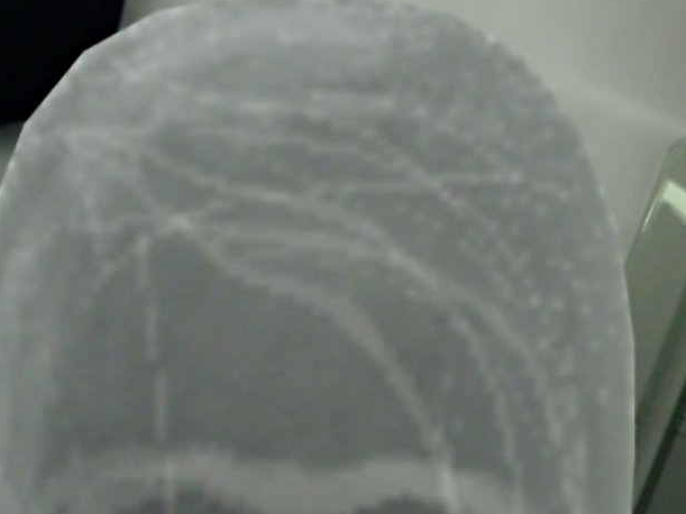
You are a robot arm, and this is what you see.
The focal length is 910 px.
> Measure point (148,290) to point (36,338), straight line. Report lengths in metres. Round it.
0.01 metres
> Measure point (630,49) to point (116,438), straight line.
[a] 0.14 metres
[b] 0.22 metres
a
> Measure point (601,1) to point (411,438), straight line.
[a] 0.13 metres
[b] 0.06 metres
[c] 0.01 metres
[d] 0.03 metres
a
